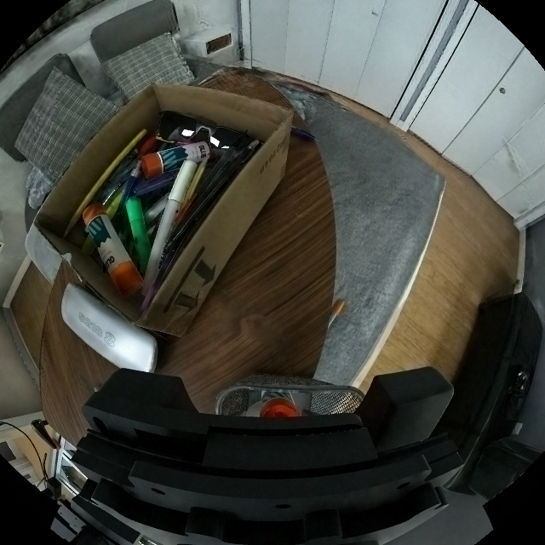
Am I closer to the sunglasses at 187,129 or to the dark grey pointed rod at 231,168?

the dark grey pointed rod

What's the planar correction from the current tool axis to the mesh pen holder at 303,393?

3.3 cm to the right / 5.6 cm down

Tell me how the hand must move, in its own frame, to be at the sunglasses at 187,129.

9.7 cm to the left / 23.0 cm up / 14.6 cm forward

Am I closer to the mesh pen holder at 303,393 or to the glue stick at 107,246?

the mesh pen holder

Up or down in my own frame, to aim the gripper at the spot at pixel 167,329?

up

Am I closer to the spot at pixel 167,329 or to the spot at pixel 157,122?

the spot at pixel 167,329

